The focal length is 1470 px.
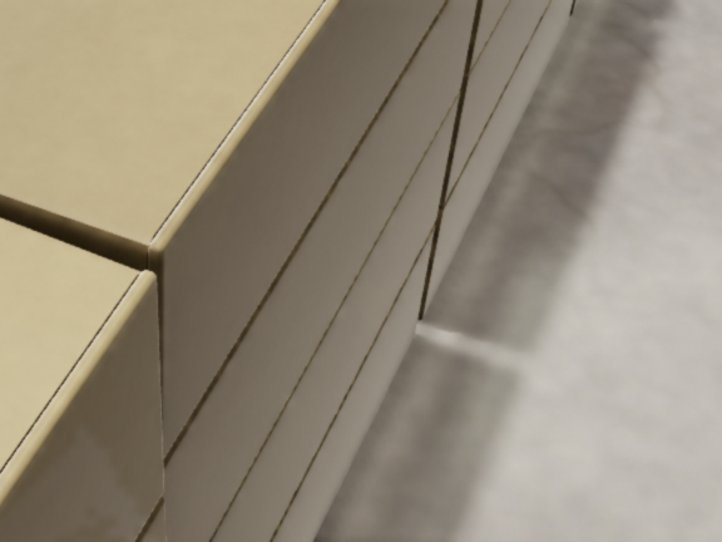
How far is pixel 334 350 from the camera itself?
336mm

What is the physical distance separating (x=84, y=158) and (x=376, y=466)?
0.742 ft

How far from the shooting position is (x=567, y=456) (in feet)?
1.404

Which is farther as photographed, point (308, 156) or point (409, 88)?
point (409, 88)

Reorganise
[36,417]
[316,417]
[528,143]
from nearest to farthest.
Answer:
[36,417] → [316,417] → [528,143]

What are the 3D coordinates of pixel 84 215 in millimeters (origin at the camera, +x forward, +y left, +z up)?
(200, 38, 8)

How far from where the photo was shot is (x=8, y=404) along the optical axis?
17.4cm

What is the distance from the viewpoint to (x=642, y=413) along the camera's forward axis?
442 mm

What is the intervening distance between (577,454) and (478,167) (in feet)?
0.323

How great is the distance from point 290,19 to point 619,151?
0.311 m

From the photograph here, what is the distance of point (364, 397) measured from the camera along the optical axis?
0.399 meters

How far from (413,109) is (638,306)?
16.9cm

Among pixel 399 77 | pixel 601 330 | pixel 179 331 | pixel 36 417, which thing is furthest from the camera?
pixel 601 330

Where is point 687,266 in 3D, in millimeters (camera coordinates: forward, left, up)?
(490, -109, 1)

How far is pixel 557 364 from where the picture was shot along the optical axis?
1.486 ft

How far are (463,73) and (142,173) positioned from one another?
18.7 centimetres

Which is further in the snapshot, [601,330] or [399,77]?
[601,330]

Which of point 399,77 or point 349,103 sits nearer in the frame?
point 349,103

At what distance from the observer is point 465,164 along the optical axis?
44.1 centimetres

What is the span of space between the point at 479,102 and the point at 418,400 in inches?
3.54

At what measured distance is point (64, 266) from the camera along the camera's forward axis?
19.0 cm

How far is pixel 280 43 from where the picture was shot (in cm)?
23.2

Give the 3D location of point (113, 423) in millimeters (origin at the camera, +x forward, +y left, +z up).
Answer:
(192, 32, -20)
